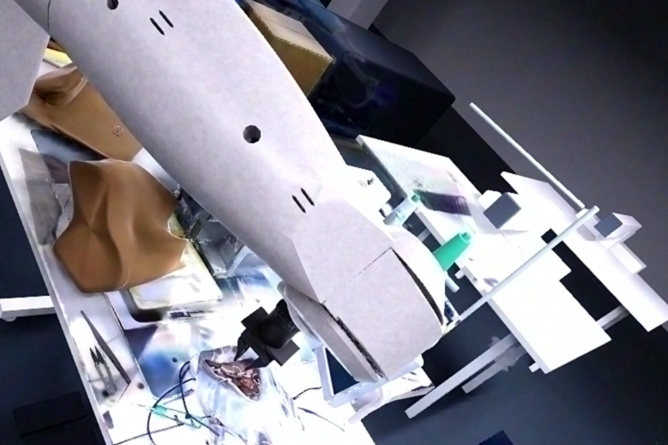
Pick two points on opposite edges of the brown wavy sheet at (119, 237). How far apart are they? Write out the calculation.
Real size ~ 24.5 cm
Edges: (115, 159), (122, 289)
Size in pixels = sqrt((122 - 115)**2 + (289 - 159)**2) = 130 px
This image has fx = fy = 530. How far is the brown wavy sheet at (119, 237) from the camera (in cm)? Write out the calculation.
Distance = focal length * real size / size in pixels = 530 * 24.5 / 130 = 99.9 cm
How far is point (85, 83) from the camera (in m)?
1.393
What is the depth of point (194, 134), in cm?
32.7
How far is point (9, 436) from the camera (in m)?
1.571
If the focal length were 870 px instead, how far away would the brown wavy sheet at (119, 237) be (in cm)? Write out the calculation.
Distance = focal length * real size / size in pixels = 870 * 24.5 / 130 = 164.0 cm
